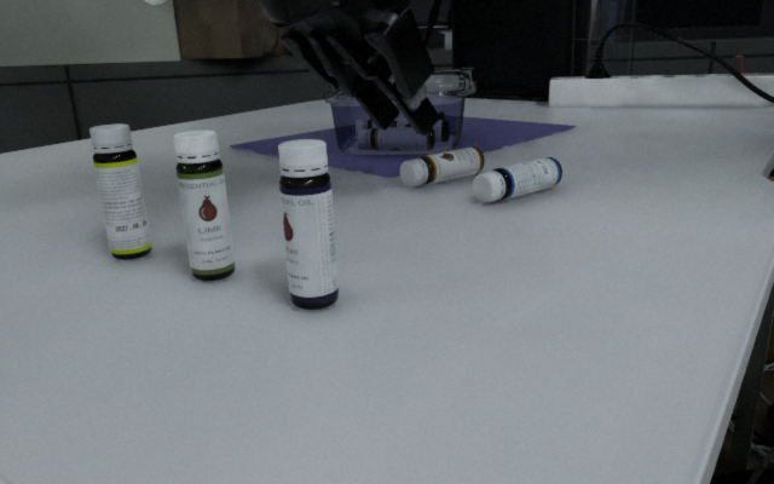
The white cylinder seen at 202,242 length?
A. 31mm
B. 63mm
B
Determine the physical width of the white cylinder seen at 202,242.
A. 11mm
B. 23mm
B
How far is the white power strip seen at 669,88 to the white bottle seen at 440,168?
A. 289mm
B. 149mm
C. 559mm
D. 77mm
C
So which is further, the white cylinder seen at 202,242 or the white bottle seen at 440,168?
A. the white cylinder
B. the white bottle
B
